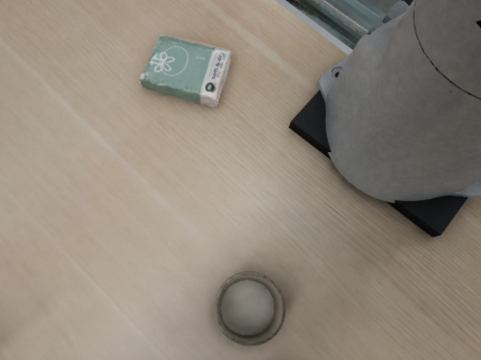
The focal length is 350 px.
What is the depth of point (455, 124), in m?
0.224
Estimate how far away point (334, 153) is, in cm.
33.2
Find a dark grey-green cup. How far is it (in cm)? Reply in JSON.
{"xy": [238, 311], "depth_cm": 30.8}
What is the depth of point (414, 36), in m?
0.213
